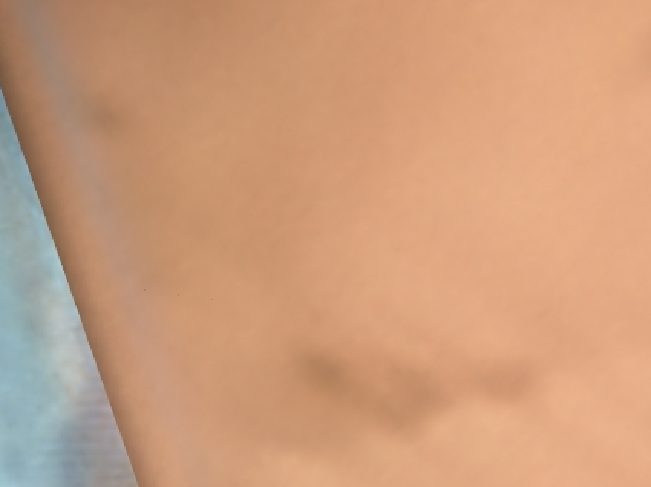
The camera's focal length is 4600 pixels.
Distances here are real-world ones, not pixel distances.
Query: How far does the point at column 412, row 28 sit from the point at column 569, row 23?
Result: Roughly 4 cm
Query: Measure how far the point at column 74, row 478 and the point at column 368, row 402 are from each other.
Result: Roughly 7 cm
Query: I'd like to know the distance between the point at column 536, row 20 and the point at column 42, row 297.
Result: Roughly 13 cm
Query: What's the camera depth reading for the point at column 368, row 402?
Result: Roughly 103 cm
